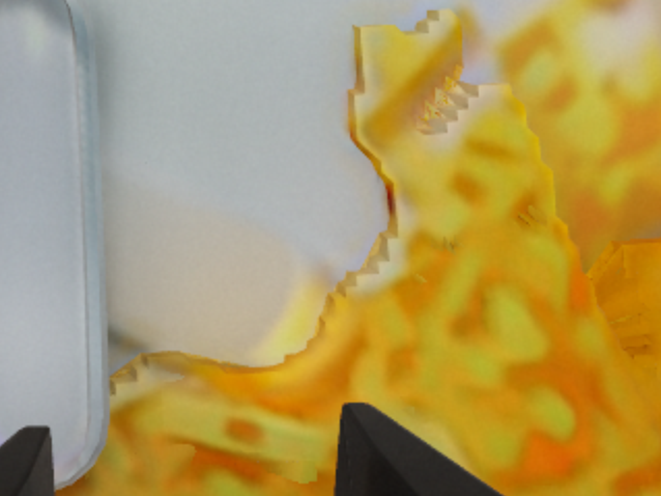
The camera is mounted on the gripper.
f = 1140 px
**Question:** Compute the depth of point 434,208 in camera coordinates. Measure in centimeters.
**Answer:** 17 cm

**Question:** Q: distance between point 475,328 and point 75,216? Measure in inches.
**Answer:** 2 in

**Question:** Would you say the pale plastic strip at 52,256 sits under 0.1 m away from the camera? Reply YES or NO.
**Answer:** NO

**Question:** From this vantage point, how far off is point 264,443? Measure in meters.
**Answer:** 0.16 m

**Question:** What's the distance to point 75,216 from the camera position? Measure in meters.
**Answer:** 0.16 m

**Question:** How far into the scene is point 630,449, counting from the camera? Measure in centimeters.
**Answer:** 17 cm

